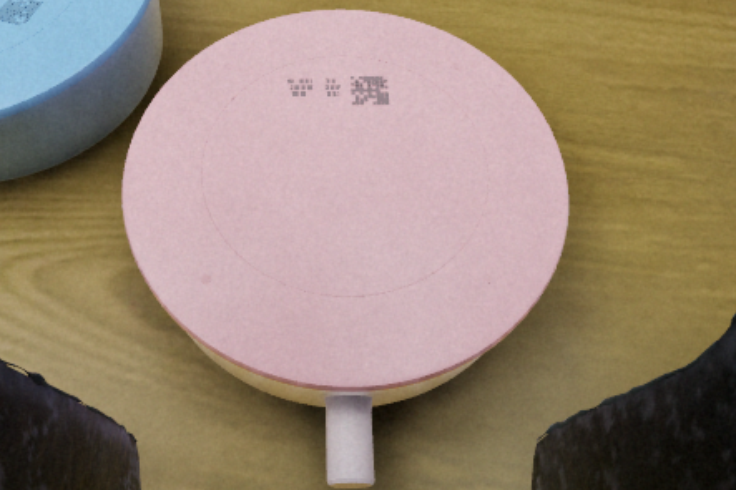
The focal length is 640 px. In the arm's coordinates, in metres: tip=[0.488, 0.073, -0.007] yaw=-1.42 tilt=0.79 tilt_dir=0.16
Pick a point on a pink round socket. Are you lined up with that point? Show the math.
Pink round socket: pixel (343, 175)
Spot straight below the gripper: (326, 469)
Gap right in the picture ~ 0.004 m
Gap up in the picture ~ 0.060 m
Picture right, in the arm's axes = (cos(yaw), sin(yaw)) = (cos(-1.42), sin(-1.42)) = (0.150, -0.989)
Picture up, in the arm's axes = (-sin(yaw), cos(yaw)) = (0.989, 0.150)
Move = gap right * picture right + gap up * picture up = 0.004 * (0.150, -0.989) + 0.060 * (0.989, 0.150) = (0.060, 0.005) m
New position = tip + move = (0.488, 0.073) + (0.060, 0.005) = (0.548, 0.078) m
Length of the move = sqrt(0.060**2 + 0.005**2) = 0.060 m
Lined up (within 0.02 m)? 0.060 >= 0.02, so no
